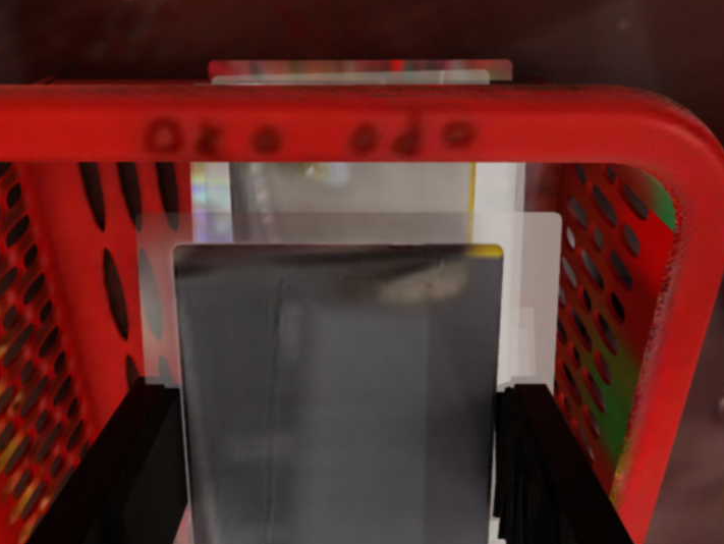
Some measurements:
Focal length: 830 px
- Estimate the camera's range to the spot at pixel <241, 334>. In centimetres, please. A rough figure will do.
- 16 cm
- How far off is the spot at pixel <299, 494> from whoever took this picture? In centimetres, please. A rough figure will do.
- 18 cm
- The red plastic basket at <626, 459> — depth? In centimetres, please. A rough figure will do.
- 22 cm
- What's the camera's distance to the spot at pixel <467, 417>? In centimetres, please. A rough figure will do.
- 17 cm
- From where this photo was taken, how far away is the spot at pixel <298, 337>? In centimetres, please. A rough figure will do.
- 16 cm
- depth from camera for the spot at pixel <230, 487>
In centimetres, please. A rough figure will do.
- 18 cm
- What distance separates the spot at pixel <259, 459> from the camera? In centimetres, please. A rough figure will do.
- 17 cm
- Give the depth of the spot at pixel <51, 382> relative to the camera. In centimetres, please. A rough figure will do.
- 26 cm
